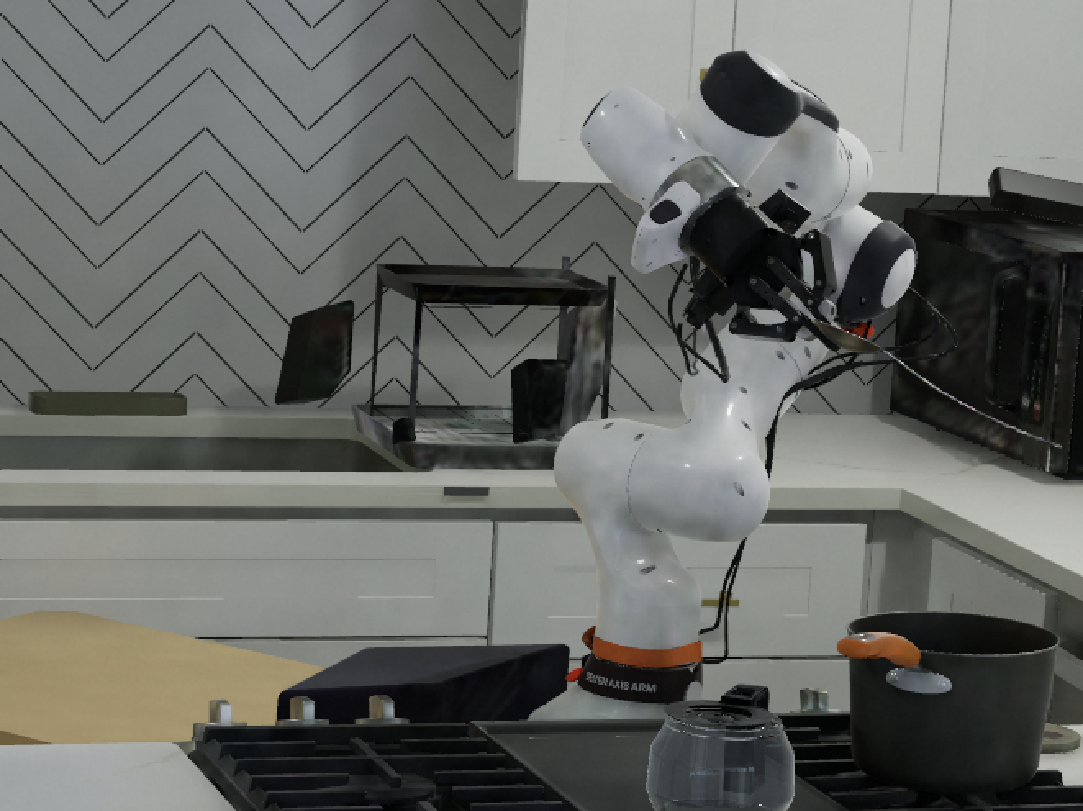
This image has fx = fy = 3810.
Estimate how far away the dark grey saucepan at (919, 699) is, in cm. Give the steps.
Physical span ≈ 17.5 cm
Endpoints: (850, 694), (1046, 710)
Span in the image = √((1046 - 850)² + (710 - 694)²) = 197 px
Distance from the camera = focal length × physical span / span in the image = 3810 × 17.5 / 197 = 338.5 cm
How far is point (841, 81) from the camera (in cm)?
541.4
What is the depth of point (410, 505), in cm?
497.6
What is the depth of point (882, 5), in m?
5.417
